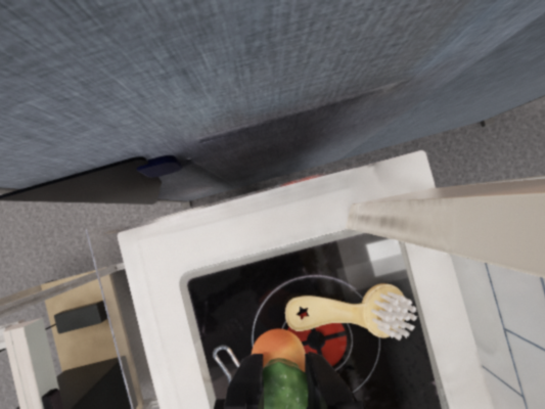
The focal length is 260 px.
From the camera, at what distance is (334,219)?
8.86 inches

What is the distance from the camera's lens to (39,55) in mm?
112

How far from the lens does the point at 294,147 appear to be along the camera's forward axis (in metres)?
0.47

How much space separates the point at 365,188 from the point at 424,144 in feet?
2.59

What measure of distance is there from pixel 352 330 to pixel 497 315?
102 millimetres

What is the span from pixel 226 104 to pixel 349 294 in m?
0.19

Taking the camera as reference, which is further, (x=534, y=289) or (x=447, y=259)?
(x=447, y=259)

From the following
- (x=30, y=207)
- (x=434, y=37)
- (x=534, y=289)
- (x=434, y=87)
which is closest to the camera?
(x=534, y=289)

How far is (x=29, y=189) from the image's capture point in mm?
270

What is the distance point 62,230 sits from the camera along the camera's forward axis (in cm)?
86.2

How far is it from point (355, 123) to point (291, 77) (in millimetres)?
240

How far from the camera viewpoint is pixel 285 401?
0.14 metres

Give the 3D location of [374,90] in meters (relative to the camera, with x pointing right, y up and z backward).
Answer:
(0.110, 0.124, -0.285)

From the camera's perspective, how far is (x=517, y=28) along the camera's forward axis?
0.758ft

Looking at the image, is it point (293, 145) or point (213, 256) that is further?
point (293, 145)

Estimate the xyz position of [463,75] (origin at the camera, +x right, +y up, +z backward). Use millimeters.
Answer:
(229, 156, -321)

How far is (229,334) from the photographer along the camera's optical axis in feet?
0.72
